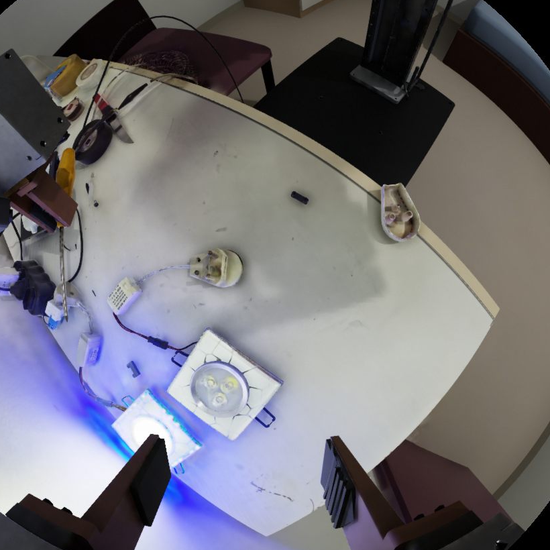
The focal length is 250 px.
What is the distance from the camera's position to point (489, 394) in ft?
2.736

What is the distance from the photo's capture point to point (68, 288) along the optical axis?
234 mm

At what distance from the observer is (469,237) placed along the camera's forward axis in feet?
2.963

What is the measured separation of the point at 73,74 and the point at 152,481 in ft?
1.978

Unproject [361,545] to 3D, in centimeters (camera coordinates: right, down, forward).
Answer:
(3.2, 8.7, 4.5)

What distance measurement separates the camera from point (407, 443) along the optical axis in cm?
83.7

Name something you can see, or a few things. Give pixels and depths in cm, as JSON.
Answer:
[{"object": "lit square spotlight", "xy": [139, 420], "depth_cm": 21.4}, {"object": "unlit square spotlight", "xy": [237, 396], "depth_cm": 20.7}, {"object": "white driver box", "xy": [120, 303], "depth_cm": 22.4}, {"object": "small open plug cover", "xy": [402, 211], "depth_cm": 21.9}]

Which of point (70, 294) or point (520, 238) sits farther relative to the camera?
point (520, 238)

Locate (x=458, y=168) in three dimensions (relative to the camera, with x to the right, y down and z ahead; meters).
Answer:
(0.885, -0.512, 0.926)

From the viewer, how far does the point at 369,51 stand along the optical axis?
0.495 m

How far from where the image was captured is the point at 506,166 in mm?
895

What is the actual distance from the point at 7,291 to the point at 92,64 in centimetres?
42.4

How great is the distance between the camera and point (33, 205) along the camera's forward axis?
0.151 meters

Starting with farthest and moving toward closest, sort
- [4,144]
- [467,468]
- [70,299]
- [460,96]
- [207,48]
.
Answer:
[460,96]
[467,468]
[207,48]
[70,299]
[4,144]

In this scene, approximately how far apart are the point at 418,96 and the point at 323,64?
31.4cm

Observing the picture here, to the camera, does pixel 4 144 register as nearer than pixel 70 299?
Yes

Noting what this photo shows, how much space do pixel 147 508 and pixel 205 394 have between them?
0.156 metres

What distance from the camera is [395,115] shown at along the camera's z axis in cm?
58.1
